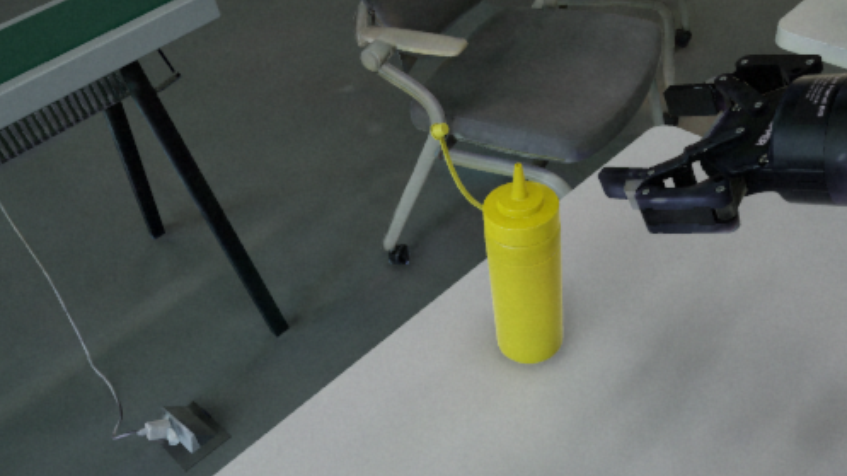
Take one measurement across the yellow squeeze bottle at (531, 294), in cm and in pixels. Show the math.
Actual span ~ 6.0 cm
Opposite edges: (492, 297), (562, 292)
Span in pixels = sqrt((562 - 492)**2 + (297 - 292)**2) = 70 px
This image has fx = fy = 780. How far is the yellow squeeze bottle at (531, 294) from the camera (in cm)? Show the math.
Depth = focal length * actual span / span in pixels = 780 * 6.0 / 70 = 66.9 cm
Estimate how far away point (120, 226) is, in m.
2.166
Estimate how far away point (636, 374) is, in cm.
70.6
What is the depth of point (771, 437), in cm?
64.8
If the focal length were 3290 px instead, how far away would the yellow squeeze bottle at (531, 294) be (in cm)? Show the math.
Depth = focal length * actual span / span in pixels = 3290 * 6.0 / 70 = 282.0 cm
